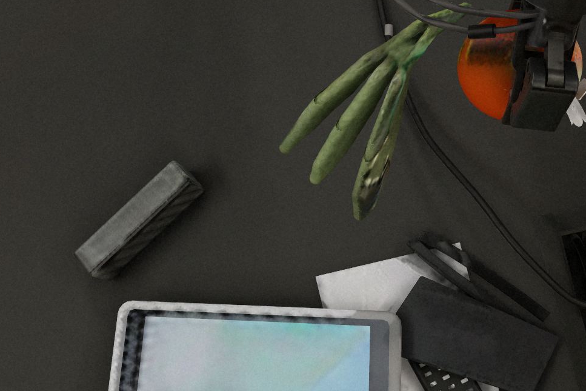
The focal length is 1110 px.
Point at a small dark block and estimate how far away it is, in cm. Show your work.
Pixel: (142, 220)
Edge pixels: (86, 272), (191, 174)
Apparent span = sqrt((191 - 86)**2 + (272 - 174)**2) = 144 px
Physical span ~ 13.1 cm
Depth = focal length * physical span / apparent span = 1110 * 13.1 / 144 = 101.0 cm
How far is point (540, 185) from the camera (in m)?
1.036
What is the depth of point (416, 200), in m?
1.048
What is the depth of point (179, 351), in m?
0.994
